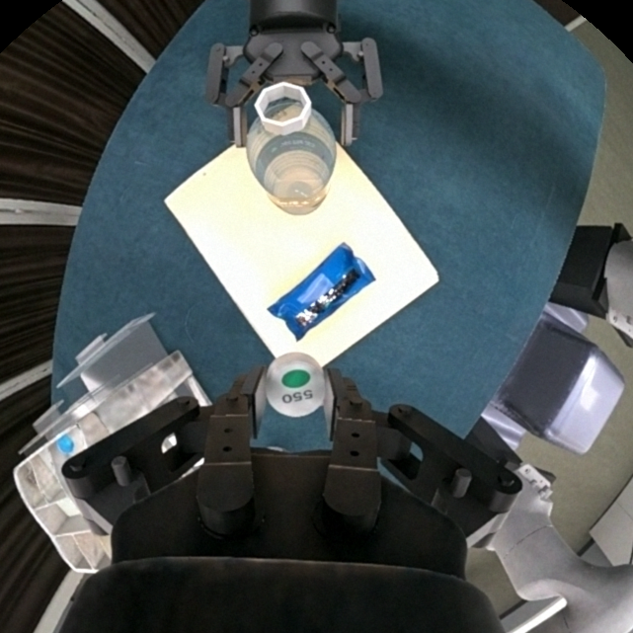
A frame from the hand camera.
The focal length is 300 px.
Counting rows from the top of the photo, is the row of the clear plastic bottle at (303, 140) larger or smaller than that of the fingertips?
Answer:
Smaller.
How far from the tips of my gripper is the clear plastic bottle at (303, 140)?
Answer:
5.4 inches.
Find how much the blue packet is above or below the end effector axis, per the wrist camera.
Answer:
Up by 1.5 inches.
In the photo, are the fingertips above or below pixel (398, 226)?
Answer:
Below.
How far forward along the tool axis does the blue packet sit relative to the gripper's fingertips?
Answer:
7.8 inches.
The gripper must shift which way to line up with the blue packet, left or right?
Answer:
Right.
